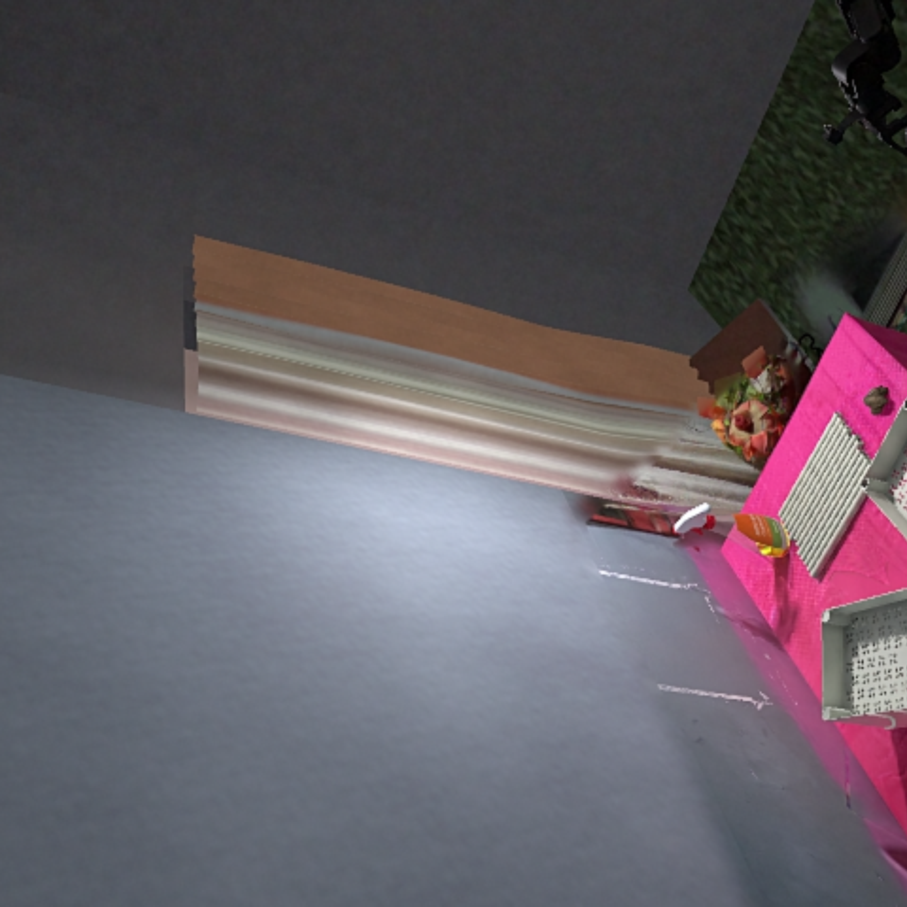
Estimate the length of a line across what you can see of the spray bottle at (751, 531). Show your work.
True size ≈ 25.9 cm
Edges: (682, 515), (789, 541)
Size in pixels = sqrt((789 - 682)^2 + (541 - 515)^2) = 110 px
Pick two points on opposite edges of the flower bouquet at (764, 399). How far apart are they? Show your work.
True size ≈ 24.8 cm
Edges: (720, 436), (793, 376)
Size in pixels = sqrt((793 - 720)^2 + (436 - 376)^2) = 94 px
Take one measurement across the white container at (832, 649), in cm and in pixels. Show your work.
True size ≈ 22.7 cm
Edges: (897, 591), (903, 715)
Size in pixels = sqrt((903 - 897)^2 + (715 - 591)^2) = 124 px
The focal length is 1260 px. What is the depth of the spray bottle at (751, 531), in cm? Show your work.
Distance from the camera = focal length * true size / size in pixels = 1260 * 25.9 / 110 = 296.7 cm
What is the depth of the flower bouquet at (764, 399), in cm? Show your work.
Distance from the camera = focal length * true size / size in pixels = 1260 * 24.8 / 94 = 332.4 cm
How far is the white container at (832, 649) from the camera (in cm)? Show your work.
Distance from the camera = focal length * true size / size in pixels = 1260 * 22.7 / 124 = 230.7 cm
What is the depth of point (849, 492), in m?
2.669
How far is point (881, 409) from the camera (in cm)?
262.6
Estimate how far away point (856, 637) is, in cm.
240.7
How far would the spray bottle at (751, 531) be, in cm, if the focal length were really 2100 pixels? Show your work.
Distance from the camera = focal length * true size / size in pixels = 2100 * 25.9 / 110 = 494.5 cm
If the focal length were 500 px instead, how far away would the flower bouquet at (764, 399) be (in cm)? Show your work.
Distance from the camera = focal length * true size / size in pixels = 500 * 24.8 / 94 = 131.9 cm
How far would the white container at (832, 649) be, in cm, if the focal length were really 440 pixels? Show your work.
Distance from the camera = focal length * true size / size in pixels = 440 * 22.7 / 124 = 80.5 cm
